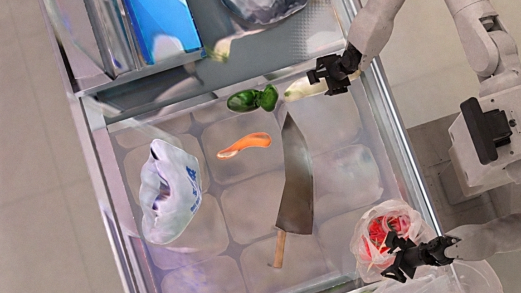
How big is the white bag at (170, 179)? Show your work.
Physical size ≈ 30.1 cm
Endpoints: (170, 144), (170, 242)
Size in pixels = 242 − 144 = 98 px
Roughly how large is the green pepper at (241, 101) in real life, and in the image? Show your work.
Physical size ≈ 11.0 cm
Endpoints: (226, 101), (261, 101)
Size in pixels = 261 − 226 = 35 px
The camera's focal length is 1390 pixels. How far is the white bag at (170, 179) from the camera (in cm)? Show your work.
Depth = focal length × physical size / size in pixels = 1390 × 30.1 / 98 = 426.9 cm
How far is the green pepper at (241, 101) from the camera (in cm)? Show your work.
Depth = focal length × physical size / size in pixels = 1390 × 11.0 / 35 = 436.9 cm
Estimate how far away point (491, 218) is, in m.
4.962
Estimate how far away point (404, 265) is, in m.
4.005
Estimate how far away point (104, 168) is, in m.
4.362
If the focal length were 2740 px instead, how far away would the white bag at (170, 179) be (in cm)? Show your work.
Depth = focal length × physical size / size in pixels = 2740 × 30.1 / 98 = 841.6 cm
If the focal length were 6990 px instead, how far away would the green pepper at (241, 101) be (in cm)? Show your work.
Depth = focal length × physical size / size in pixels = 6990 × 11.0 / 35 = 2196.9 cm
